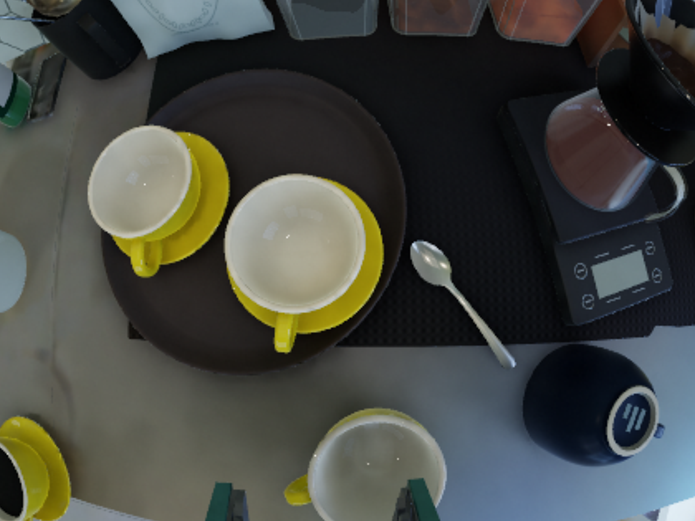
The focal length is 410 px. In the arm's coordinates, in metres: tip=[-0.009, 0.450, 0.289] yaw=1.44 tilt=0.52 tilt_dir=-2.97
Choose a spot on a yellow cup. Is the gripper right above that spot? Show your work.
Yellow cup: at (313, 262)
Spot straight below the gripper: (352, 386)
Error right in the image ≈ -0.028 m
Error up in the image ≈ 0.100 m
Image right, in the arm's axes = (cos(yaw), sin(yaw)) = (cos(1.44), sin(1.44)) = (0.130, 0.991)
Image up, in the arm's axes = (-sin(yaw), cos(yaw)) = (-0.991, 0.130)
Move = error right × image right + error up × image up = -0.028 × (0.130, 0.991) + 0.100 × (-0.991, 0.130) = (-0.103, -0.015) m
Target = tip + move = (-0.009, 0.450) + (-0.103, -0.015) = (-0.112, 0.435) m
Distance to move = √((-0.103)² + (-0.015)²) = 0.104 m
Lined up (within 0.02 m)? 0.104 ≥ 0.02, so no
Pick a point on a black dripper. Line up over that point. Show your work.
Black dripper: at (642, 103)
Spot straight below the gripper: (352, 386)
Error right in the image ≈ 0.194 m
Error up in the image ≈ 0.175 m
Image right, in the arm's axes = (cos(yaw), sin(yaw)) = (cos(1.44), sin(1.44)) = (0.130, 0.991)
Image up, in the arm's axes = (-sin(yaw), cos(yaw)) = (-0.991, 0.130)
Move = error right × image right + error up × image up = 0.194 × (0.130, 0.991) + 0.175 × (-0.991, 0.130) = (-0.148, 0.215) m
Target = tip + move = (-0.009, 0.450) + (-0.148, 0.215) = (-0.157, 0.665) m
Distance to move = √((-0.148)² + 0.215²) = 0.261 m
Already lined up (within 0.02 m)? 0.261 ≥ 0.02, so no
